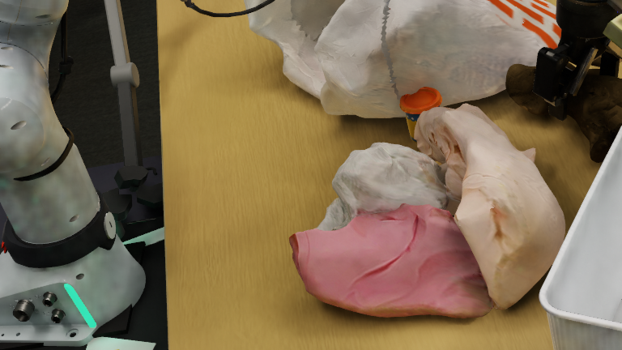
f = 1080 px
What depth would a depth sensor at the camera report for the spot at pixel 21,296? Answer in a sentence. From the lens, the spot at pixel 21,296 is about 136 cm away.
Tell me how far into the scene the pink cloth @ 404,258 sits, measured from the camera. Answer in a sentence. From the viewpoint of this photo, the pink cloth @ 404,258 is 109 cm away.
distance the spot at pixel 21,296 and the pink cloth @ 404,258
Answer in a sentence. The segment joining the spot at pixel 21,296 and the pink cloth @ 404,258 has a length of 53 cm.
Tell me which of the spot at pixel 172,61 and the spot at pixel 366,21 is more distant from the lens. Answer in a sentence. When the spot at pixel 172,61 and the spot at pixel 366,21 are compared by camera distance, the farther is the spot at pixel 172,61.
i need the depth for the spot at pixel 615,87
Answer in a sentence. Along the camera's viewing axis, the spot at pixel 615,87 is 125 cm out.
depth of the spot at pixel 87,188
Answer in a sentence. Seen from the camera, the spot at pixel 87,188 lies at a depth of 131 cm.
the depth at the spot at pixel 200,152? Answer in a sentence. From the viewpoint of this photo, the spot at pixel 200,152 is 144 cm away.
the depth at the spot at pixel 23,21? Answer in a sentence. The estimated depth of the spot at pixel 23,21 from the camera is 115 cm.
